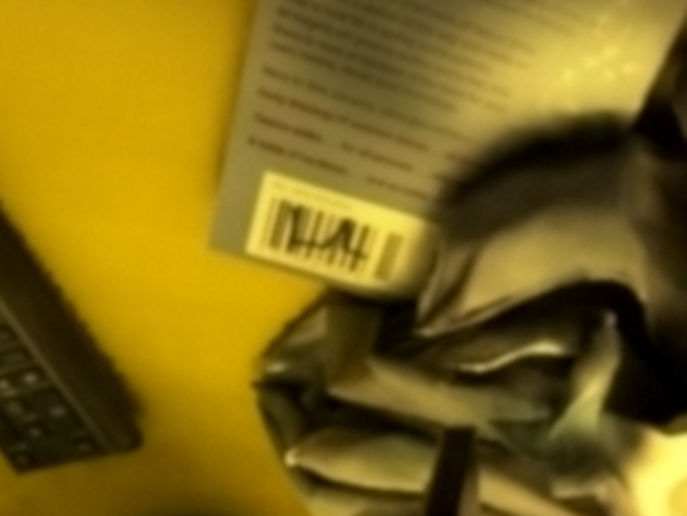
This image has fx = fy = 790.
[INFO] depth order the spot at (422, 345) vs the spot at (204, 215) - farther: the spot at (204, 215)
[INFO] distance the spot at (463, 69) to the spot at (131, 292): 15.9 centimetres
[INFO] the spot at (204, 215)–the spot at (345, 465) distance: 10.1 centimetres
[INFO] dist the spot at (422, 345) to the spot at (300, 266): 5.1 centimetres
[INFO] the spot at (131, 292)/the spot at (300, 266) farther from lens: the spot at (131, 292)
